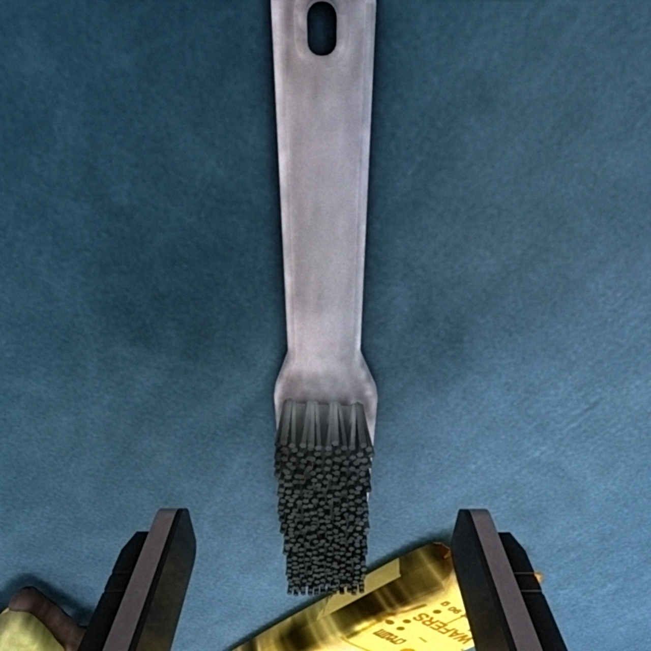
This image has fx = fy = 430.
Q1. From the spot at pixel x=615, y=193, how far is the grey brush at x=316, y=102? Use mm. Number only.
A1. 91

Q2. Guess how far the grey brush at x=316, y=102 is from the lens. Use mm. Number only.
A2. 104

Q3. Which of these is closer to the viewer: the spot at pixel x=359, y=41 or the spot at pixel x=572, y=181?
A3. spot at pixel x=359, y=41

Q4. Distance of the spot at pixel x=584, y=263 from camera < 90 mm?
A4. no

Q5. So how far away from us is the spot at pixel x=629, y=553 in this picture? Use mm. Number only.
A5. 213

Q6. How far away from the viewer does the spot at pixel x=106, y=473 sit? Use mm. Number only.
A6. 184

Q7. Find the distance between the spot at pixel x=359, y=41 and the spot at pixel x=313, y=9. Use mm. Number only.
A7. 17

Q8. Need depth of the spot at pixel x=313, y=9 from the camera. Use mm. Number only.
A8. 103

